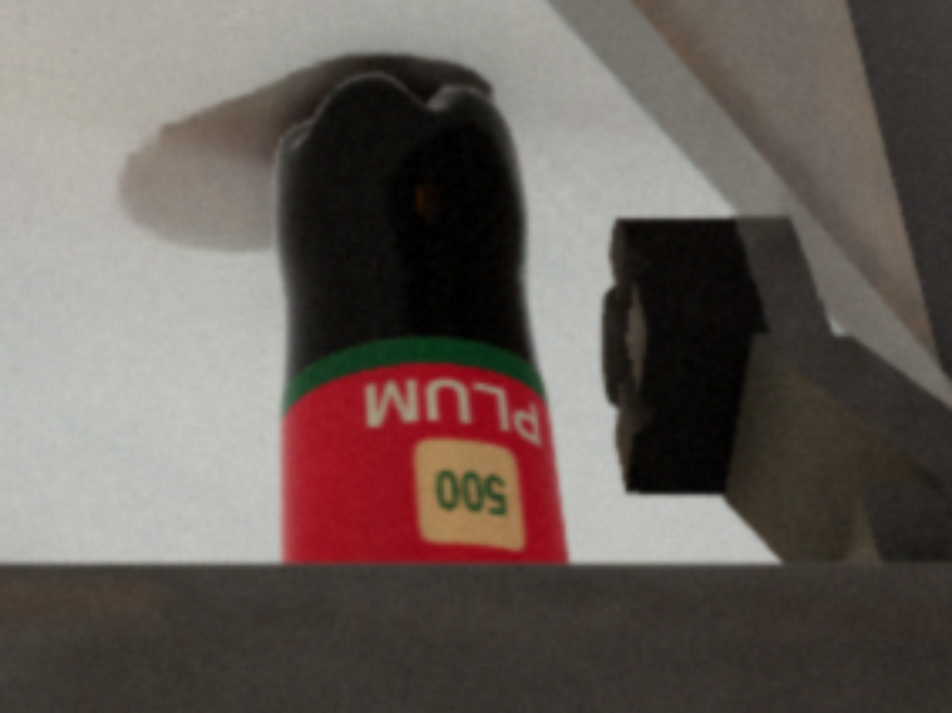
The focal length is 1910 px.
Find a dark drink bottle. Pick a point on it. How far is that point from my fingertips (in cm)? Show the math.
Where the fingertips would meet: at (242, 266), depth ≈ 16.8 cm
Dark drink bottle: at (375, 274), depth ≈ 43.5 cm
Forward = object depth - fingertip depth = 43.5 - 16.8 = 26.7 cm
Right of the fingertips ≈ 2.3 cm
Down from the fingertips ≈ 2.5 cm
Distance = √(forward² + right² + down²) = √(26.7² + 2.3² + 2.5²) = 26.9 cm
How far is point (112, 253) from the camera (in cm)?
54.6
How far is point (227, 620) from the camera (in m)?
0.11
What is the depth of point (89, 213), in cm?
52.9
